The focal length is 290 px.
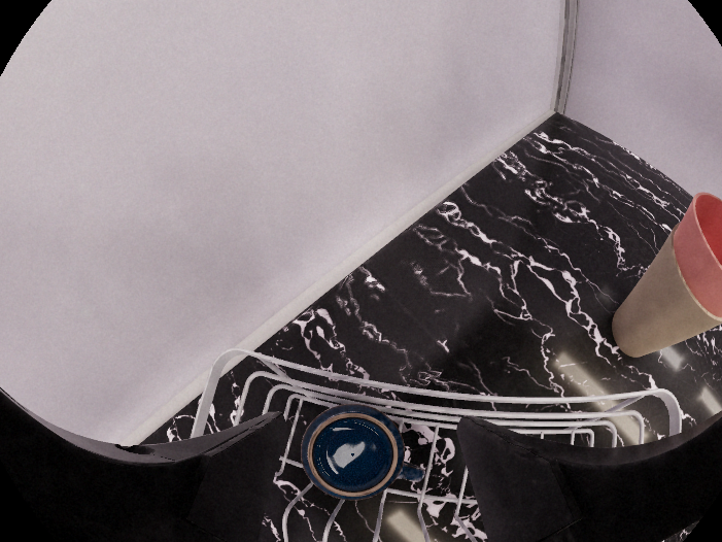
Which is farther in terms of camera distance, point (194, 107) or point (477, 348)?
point (477, 348)

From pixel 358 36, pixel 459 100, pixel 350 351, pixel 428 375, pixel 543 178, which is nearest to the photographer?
pixel 358 36

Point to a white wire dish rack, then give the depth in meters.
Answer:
(215,376), 0.171 meters

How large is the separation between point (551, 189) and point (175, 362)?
1.744 feet

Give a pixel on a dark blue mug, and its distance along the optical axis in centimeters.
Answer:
(366,448), 13.9 centimeters

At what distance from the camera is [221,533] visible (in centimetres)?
4.8

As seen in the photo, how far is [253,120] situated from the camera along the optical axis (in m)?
0.186

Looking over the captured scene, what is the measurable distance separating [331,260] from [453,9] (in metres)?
0.326

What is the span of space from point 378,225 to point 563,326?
24.8 centimetres

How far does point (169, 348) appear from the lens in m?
0.264

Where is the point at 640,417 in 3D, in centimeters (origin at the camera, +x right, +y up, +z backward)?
(18.9, -10.2, -10.9)

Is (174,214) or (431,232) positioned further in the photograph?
(431,232)

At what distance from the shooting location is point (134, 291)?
201 mm

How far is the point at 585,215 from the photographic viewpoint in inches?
11.31

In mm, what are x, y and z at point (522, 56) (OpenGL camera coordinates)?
(245, 330, -302)

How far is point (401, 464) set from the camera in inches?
5.66

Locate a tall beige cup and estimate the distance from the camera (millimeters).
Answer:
[664,286], 123 millimeters

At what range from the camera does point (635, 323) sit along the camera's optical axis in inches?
6.50

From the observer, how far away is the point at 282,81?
7.03 inches

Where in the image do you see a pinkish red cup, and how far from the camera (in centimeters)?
(693, 251), 9.1 centimeters

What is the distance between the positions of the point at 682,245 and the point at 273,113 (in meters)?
0.316
